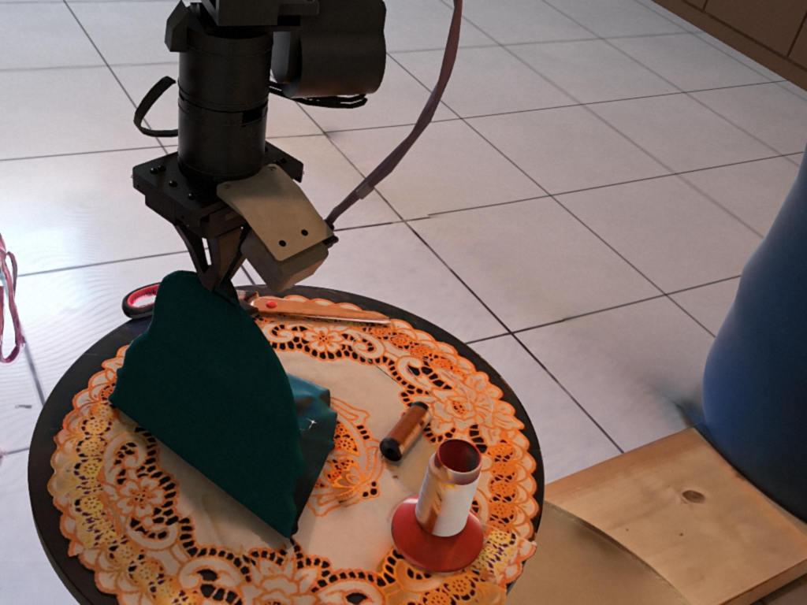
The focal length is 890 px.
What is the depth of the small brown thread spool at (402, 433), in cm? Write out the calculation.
Actual size ≈ 6.2 cm
Opposite edges: (384, 458), (426, 404)
Size in pixels = √((426 - 384)² + (458 - 404)²) = 68 px
Distance from the camera = focal length · actual size / size in pixels = 890 · 6.2 / 68 = 81.1 cm
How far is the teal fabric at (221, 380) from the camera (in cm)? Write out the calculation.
Actual size ≈ 18.2 cm
Opposite edges: (149, 324), (325, 461)
Size in pixels = √((325 - 149)² + (461 - 324)²) = 223 px
Distance from the camera = focal length · actual size / size in pixels = 890 · 18.2 / 223 = 72.6 cm
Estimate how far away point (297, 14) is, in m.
0.535
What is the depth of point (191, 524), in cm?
67.5
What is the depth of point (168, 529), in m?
0.668
